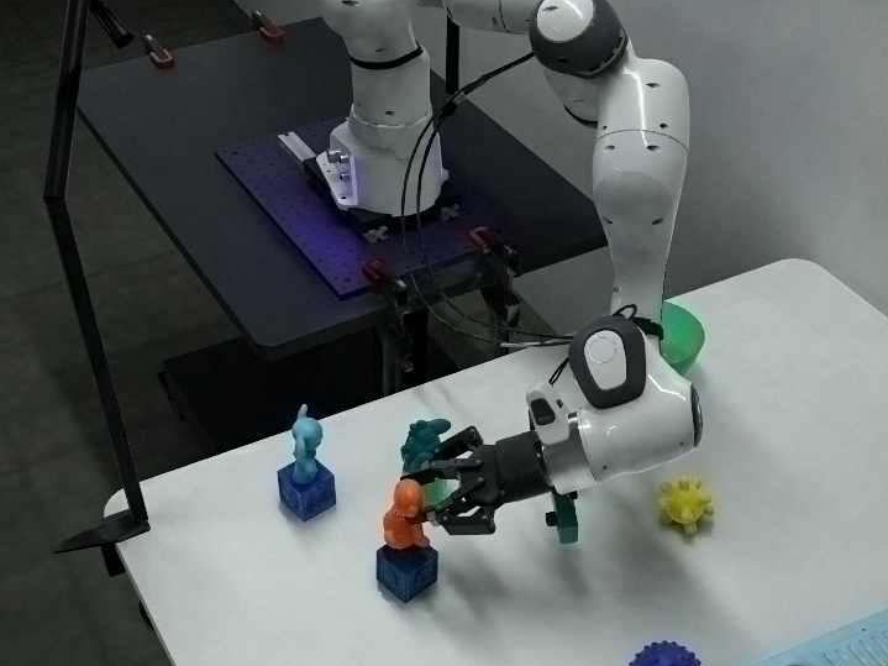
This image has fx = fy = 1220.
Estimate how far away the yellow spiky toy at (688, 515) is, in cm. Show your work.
Real span ≈ 6.7 cm
Endpoints: (678, 485), (694, 533)
Span in pixels = √((694 - 678)² + (533 - 485)²) = 51 px
Distance from the camera = focal length × real span / span in pixels = 1220 × 6.7 / 51 = 160.3 cm
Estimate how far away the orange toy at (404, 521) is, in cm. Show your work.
Real span ≈ 8.1 cm
Endpoints: (401, 480), (407, 546)
Span in pixels = √((407 - 401)² + (546 - 480)²) = 66 px
Distance from the camera = focal length × real span / span in pixels = 1220 × 8.1 / 66 = 149.7 cm
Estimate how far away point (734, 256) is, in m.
2.21
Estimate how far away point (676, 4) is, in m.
2.12
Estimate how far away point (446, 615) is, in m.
1.47
